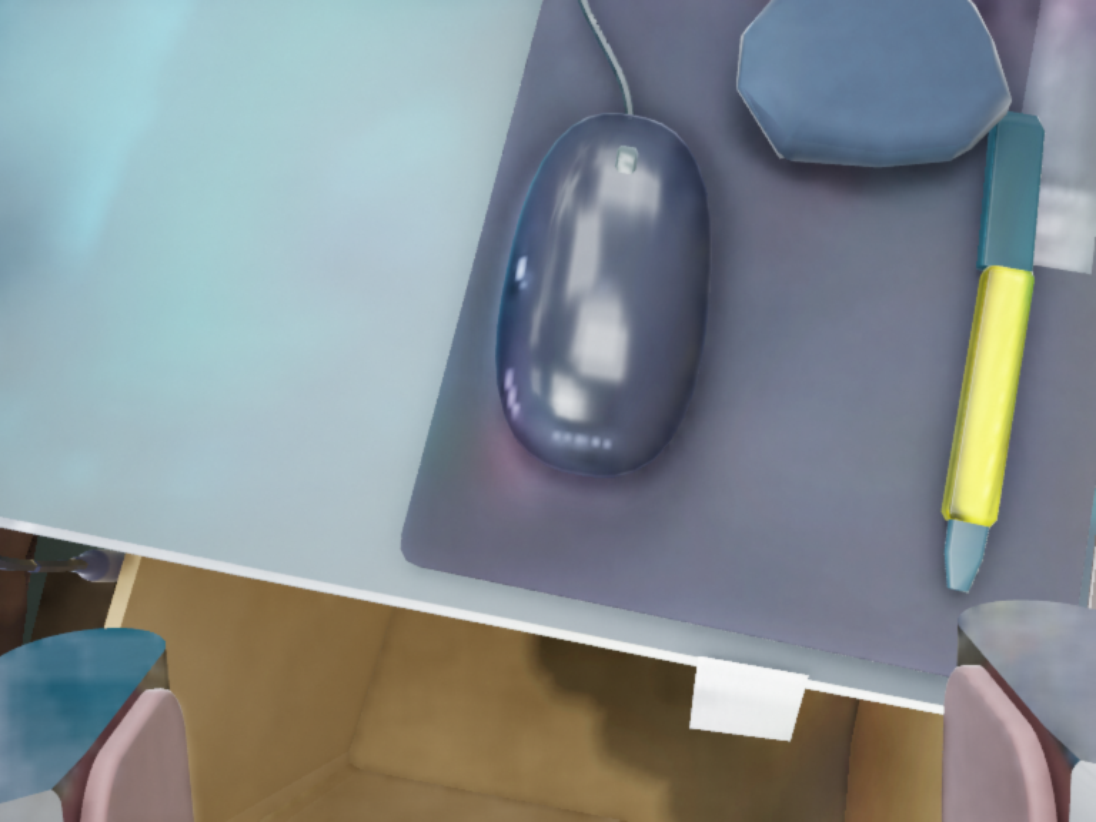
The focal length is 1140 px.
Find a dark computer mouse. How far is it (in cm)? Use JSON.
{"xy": [614, 366], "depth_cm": 30.4}
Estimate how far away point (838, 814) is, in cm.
100.5
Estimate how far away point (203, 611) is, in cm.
52.0
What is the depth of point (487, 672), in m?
1.028
